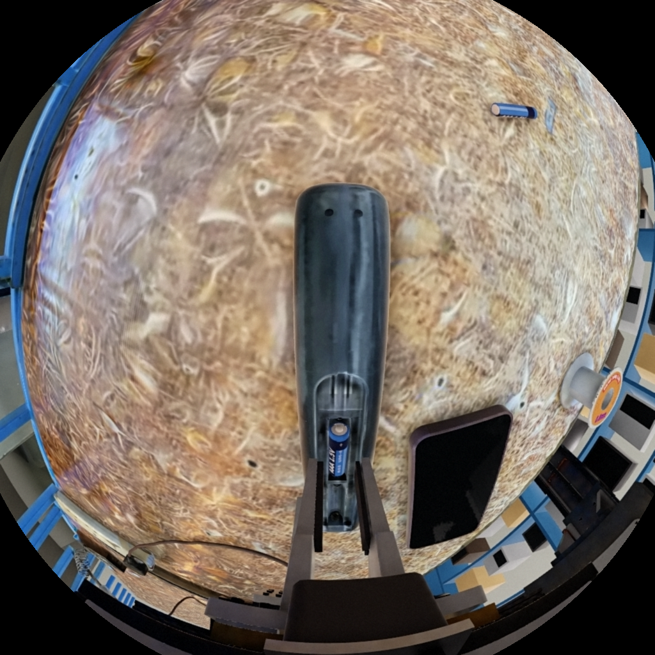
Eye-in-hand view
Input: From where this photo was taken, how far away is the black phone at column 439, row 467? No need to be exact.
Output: It's 14 cm away.
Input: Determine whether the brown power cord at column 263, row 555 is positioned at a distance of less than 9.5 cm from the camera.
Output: No.
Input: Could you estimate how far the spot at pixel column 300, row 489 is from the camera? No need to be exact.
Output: It's roughly 16 cm from the lens.
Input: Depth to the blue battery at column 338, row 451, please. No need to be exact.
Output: About 12 cm.
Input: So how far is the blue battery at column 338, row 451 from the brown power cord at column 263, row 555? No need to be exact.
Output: I get 19 cm.
